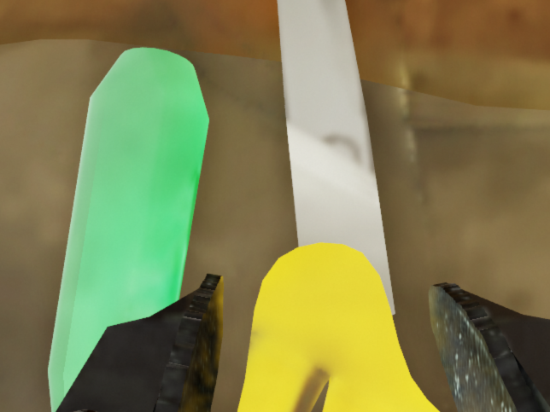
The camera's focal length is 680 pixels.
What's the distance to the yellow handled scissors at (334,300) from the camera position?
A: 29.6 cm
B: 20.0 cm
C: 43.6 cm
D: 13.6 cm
D: 13.6 cm
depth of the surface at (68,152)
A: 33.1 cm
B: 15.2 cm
B: 15.2 cm
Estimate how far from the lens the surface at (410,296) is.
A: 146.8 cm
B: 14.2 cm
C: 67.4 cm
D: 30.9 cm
B: 14.2 cm
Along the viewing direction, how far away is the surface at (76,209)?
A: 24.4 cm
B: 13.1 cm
B: 13.1 cm
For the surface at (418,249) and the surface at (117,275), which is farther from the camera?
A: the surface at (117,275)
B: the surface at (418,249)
B: the surface at (418,249)
